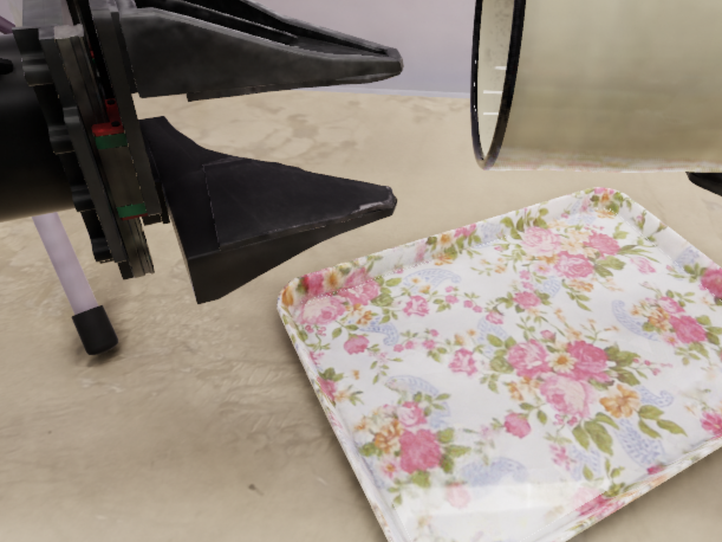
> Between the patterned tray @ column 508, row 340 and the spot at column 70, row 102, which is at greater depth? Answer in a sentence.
In terms of distance to the camera, between the patterned tray @ column 508, row 340 and the spot at column 70, row 102 the larger belongs to the patterned tray @ column 508, row 340.
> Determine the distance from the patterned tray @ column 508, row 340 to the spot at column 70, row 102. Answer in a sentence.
The Euclidean distance from the patterned tray @ column 508, row 340 to the spot at column 70, row 102 measures 28.2 centimetres.
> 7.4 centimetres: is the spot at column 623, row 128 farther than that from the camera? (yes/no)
Yes.
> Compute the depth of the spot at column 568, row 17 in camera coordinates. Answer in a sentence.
Looking through the camera, the spot at column 568, row 17 is about 12.9 centimetres away.
